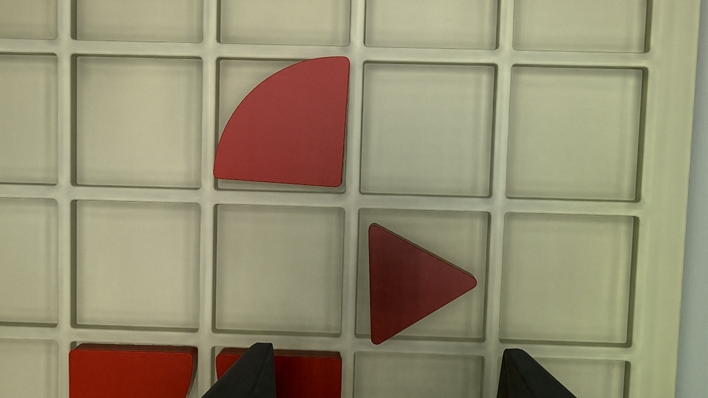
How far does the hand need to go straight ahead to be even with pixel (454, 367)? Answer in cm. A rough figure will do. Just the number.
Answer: 3
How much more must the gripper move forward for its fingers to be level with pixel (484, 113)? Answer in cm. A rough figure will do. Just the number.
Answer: 5
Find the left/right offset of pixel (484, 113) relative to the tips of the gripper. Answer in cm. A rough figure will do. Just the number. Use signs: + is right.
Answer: 2
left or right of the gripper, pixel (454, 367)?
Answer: right
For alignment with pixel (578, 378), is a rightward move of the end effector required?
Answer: yes
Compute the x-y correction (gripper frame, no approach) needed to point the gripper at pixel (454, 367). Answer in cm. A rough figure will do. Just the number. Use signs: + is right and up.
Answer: 2, -2
